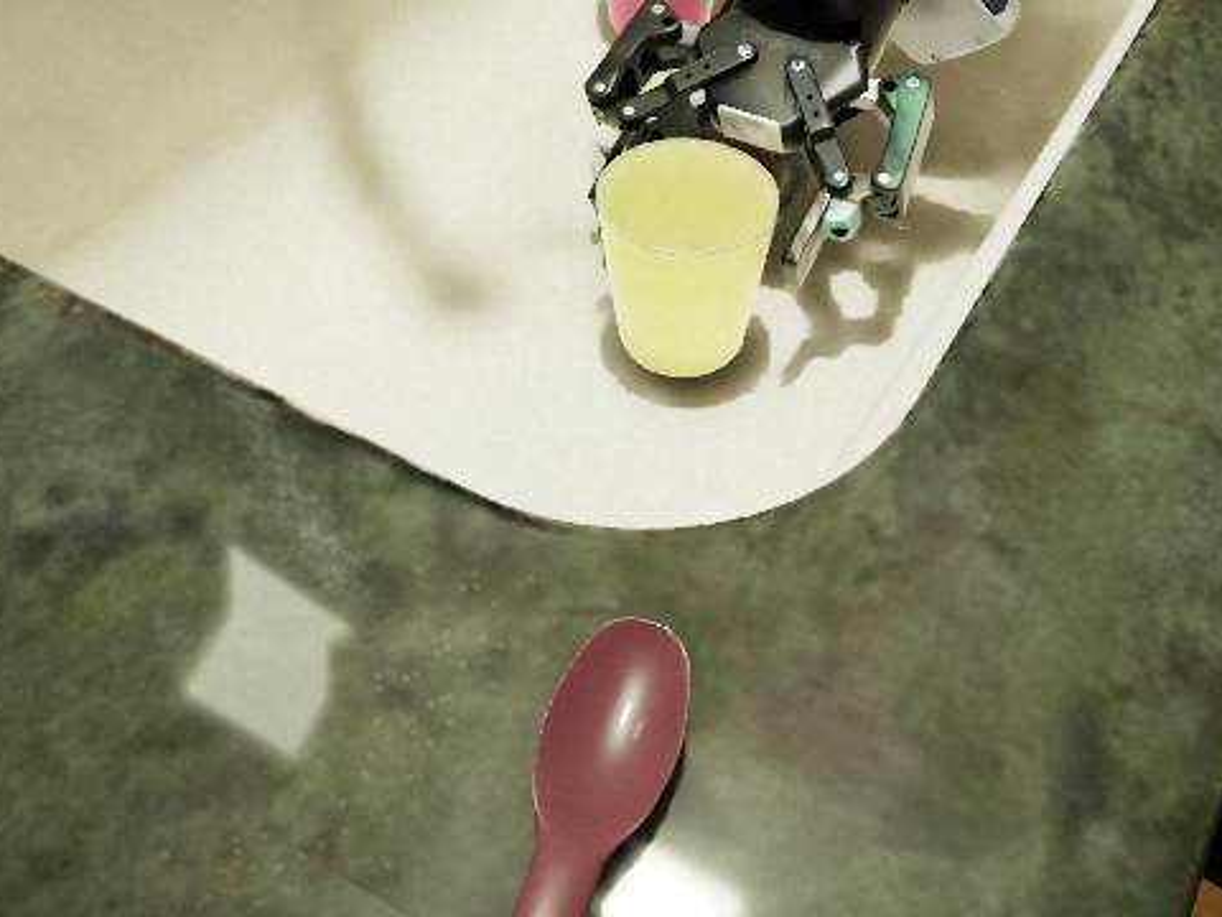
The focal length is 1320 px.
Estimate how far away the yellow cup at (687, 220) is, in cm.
57.4
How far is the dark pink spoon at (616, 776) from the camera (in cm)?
23.8
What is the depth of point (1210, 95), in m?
0.386
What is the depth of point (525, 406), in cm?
58.2
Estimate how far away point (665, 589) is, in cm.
27.1
